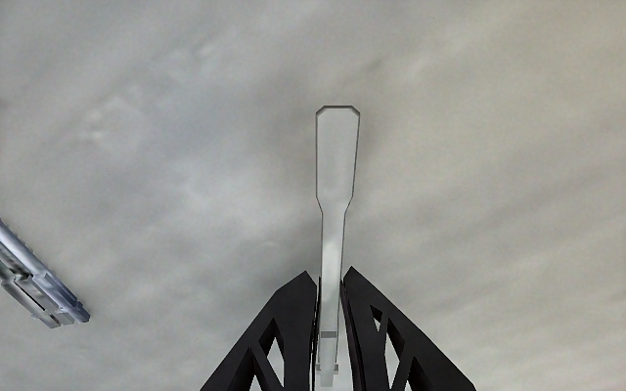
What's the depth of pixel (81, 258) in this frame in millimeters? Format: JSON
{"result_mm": 156}
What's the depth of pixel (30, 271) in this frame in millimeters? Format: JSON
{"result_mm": 158}
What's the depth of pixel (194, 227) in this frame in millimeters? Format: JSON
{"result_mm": 146}
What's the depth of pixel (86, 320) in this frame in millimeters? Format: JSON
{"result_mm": 175}
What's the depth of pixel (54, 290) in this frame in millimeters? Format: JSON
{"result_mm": 162}
